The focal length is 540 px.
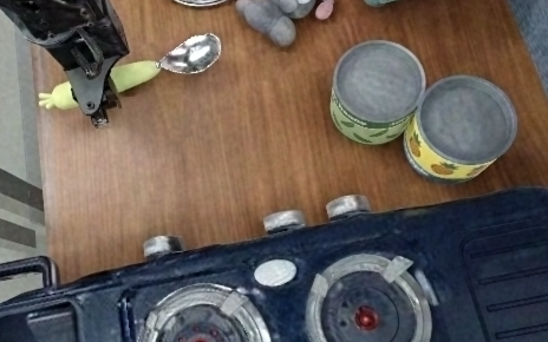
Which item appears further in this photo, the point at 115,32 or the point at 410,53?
the point at 410,53

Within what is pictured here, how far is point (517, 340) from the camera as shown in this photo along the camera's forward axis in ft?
1.116

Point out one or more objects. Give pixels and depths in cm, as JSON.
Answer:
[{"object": "spoon", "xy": [184, 58], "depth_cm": 42.7}, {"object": "yellow pineapple can", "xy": [454, 175], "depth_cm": 38.7}]

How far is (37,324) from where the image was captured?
1.247ft

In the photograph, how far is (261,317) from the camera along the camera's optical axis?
34.7 cm

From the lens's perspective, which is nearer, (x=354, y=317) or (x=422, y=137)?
(x=354, y=317)

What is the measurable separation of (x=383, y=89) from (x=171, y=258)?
0.189 metres

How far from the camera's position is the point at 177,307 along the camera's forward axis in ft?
1.136

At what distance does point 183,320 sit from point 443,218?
7.05 inches

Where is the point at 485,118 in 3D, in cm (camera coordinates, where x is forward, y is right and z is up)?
(37.6, 14.3, 3.6)

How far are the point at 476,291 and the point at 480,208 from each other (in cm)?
5.2

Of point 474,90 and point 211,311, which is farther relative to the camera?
point 474,90

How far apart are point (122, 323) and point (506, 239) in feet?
0.824

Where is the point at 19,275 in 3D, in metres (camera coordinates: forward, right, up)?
(0.368, -0.178, -0.073)

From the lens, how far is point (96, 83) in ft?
1.159

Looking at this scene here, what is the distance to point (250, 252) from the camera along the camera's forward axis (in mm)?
357

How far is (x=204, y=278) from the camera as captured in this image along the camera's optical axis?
1.174 ft

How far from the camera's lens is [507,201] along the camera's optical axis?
35.9 centimetres
